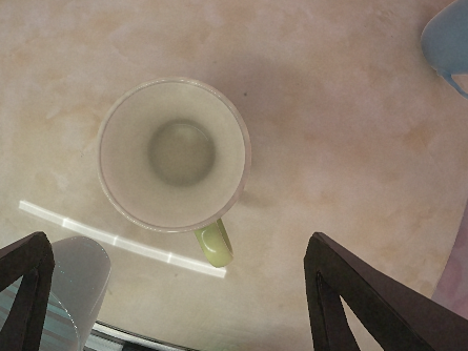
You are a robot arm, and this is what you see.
I want to know the distance between the gripper fingertips and the spot at <345, 176>.
Answer: 0.215 m
To get my fingers lined up with the spot at <406, 152>, which way and how far do I move sideways?
Answer: right by 0.226 m
How far left/right must the TCP travel to sit in line with the spot at <424, 126>?
Answer: right by 0.255 m
How far is the cup @ <182, 137> from my fingertips?
Answer: 0.155 m
